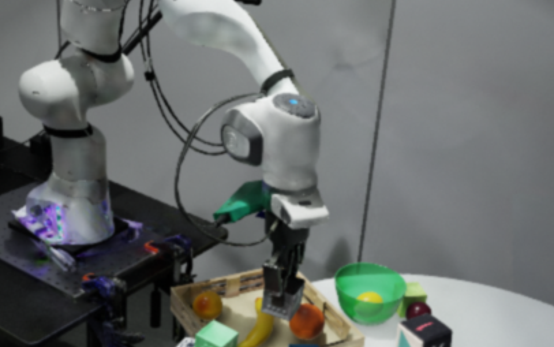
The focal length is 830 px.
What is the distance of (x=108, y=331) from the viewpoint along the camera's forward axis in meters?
1.637

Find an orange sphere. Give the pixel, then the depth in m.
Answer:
[309,318], 1.619 m

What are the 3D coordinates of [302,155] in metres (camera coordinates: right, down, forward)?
(0.038, -0.028, 1.266)

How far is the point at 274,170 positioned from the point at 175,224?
0.722 m

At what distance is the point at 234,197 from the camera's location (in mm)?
1371

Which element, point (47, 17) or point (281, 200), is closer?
point (281, 200)

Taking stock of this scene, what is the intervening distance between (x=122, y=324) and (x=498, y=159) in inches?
51.45

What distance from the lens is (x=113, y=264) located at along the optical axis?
174.9 centimetres

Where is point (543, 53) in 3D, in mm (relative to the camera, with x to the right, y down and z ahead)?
(735, -329, 2314)

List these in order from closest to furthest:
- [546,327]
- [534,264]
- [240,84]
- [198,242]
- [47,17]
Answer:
[546,327] < [198,242] < [534,264] < [240,84] < [47,17]

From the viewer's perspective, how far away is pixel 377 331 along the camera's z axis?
5.611 feet

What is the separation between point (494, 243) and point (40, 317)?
4.927ft

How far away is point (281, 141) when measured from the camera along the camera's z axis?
1.259 m

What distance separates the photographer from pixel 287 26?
2.617 metres

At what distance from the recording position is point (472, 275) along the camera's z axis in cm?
264.0

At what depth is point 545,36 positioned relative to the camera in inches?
90.43

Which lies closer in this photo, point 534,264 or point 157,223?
point 157,223

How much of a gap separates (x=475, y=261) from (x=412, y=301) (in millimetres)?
931

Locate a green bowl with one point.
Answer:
(370, 275)
